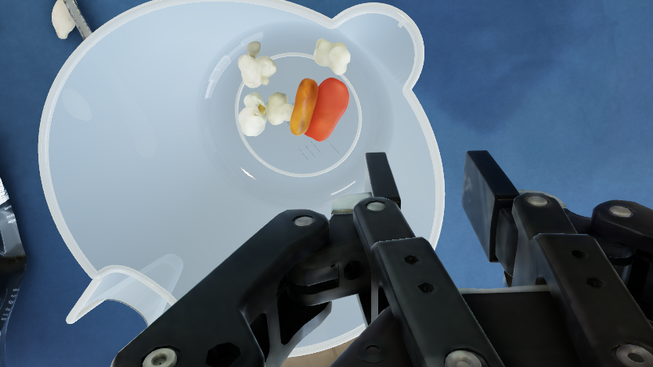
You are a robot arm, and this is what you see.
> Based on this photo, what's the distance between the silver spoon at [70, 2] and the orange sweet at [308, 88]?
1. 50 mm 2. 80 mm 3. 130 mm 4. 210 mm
3
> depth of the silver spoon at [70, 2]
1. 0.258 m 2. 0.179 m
1
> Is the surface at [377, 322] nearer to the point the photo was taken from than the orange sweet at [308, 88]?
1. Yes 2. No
1
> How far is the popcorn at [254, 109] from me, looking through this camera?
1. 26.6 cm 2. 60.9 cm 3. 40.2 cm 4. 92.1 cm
1
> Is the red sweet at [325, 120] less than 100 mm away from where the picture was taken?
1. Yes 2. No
2
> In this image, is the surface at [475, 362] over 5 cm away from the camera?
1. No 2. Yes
2
